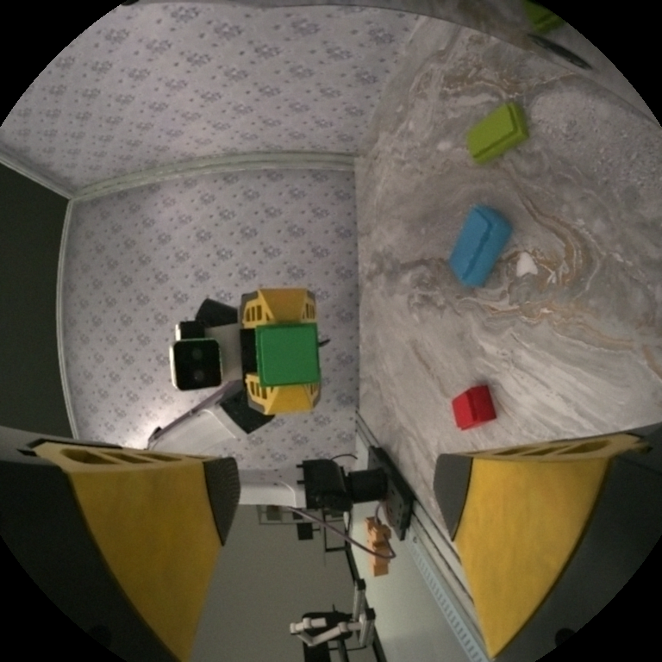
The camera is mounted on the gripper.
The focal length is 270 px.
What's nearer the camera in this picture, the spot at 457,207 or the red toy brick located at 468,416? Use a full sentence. Of the spot at 457,207 and the red toy brick located at 468,416, the one in front from the camera's view is the red toy brick located at 468,416.
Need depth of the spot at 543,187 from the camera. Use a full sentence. The range from the camera to the spot at 543,187 is 0.123m.
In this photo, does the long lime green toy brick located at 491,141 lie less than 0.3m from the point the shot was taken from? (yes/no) yes
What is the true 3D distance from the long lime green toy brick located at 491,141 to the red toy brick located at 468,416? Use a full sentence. The long lime green toy brick located at 491,141 and the red toy brick located at 468,416 are 0.223m apart.
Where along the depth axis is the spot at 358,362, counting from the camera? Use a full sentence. Seen from the camera, the spot at 358,362 lies at a depth of 0.729m.
